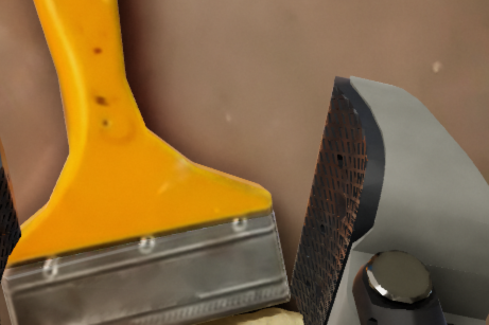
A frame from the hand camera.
How far is point column 198, row 307 from where the fingertips are?

0.103 m

Please say distance from gripper finger tip until point column 132, row 179.

0.080 m

Does point column 93, row 73 appear on the right-hand side relative to the gripper? (yes/no)

no

What's the distance to point column 93, row 73 from the camera position?

0.206 m

